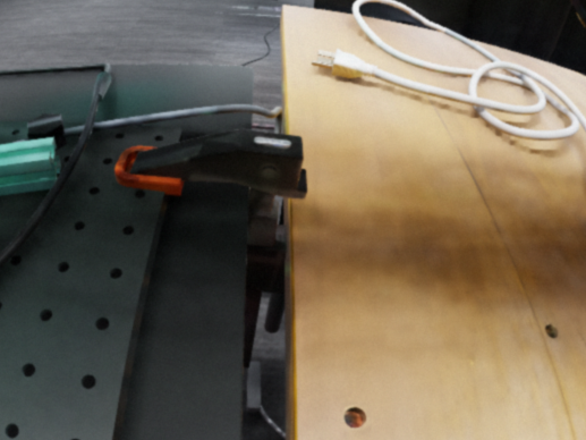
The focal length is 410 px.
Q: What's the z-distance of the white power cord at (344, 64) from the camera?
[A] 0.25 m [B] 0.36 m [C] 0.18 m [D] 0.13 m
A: B
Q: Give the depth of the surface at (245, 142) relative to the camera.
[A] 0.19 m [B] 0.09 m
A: A
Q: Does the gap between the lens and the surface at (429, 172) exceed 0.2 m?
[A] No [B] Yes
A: B
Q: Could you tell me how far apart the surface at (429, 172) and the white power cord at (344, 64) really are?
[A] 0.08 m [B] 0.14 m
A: B
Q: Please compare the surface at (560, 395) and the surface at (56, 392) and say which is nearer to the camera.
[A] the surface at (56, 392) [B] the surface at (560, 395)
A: A
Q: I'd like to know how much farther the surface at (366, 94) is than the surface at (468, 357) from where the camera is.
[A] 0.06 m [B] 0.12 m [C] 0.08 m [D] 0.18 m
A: D
